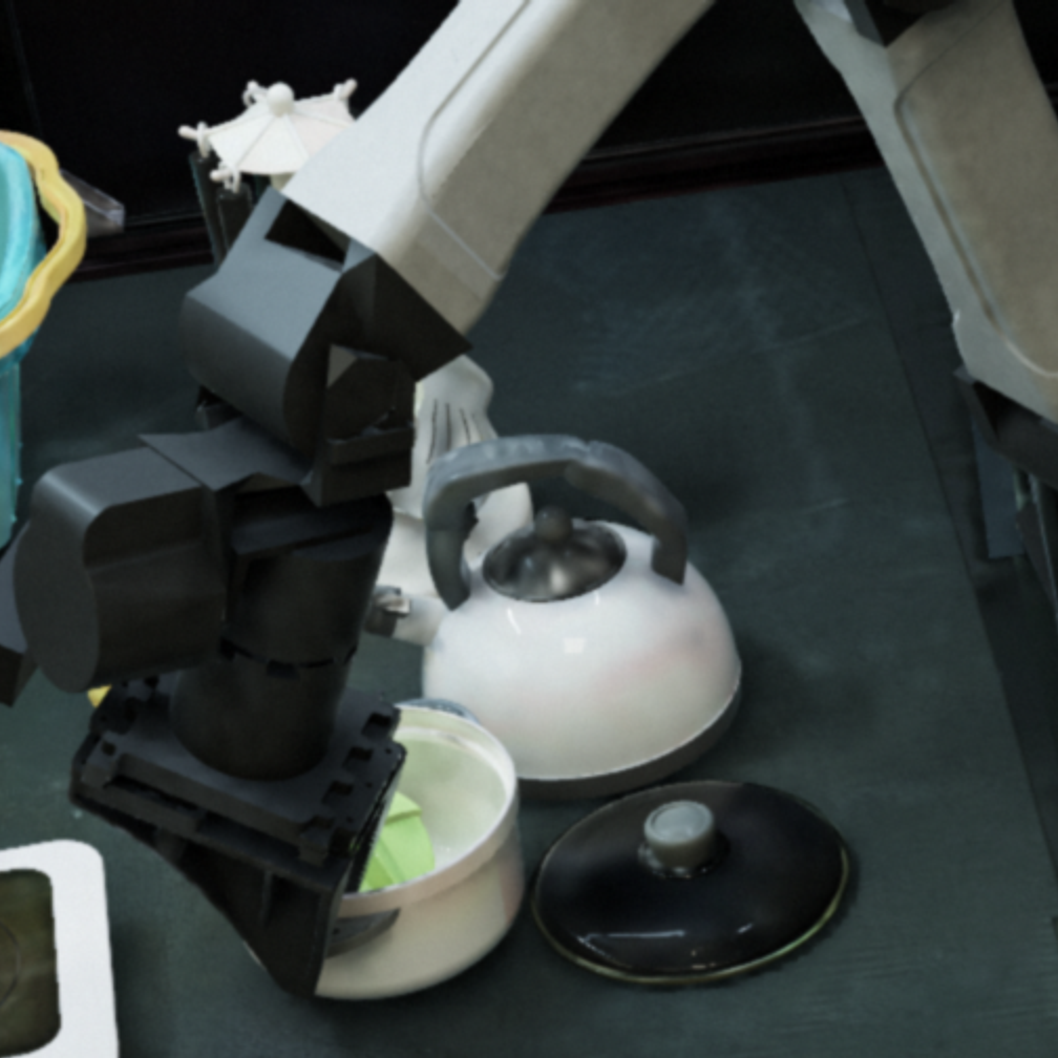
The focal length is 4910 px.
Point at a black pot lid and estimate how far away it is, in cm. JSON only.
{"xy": [710, 855], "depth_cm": 181.8}
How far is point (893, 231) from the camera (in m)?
2.206
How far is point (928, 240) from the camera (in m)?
1.772
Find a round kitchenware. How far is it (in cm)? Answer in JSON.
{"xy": [588, 718], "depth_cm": 186.5}
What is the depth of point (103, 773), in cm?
167.7
